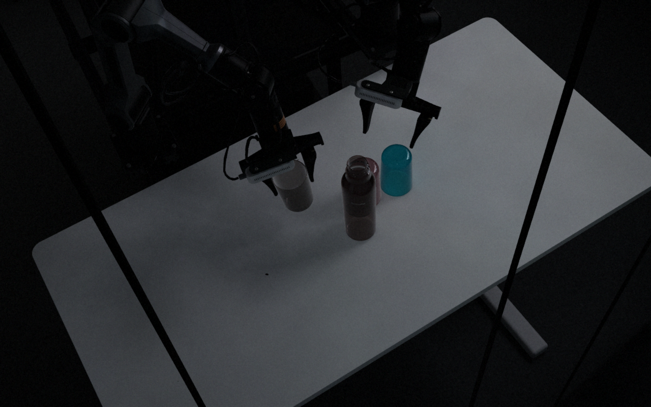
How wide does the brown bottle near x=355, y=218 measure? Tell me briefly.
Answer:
Approximately 0.06 m.
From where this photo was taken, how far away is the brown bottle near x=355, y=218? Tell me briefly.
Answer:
1.52 m from the camera.
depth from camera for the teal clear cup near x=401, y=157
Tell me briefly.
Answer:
1.58 m, roughly.
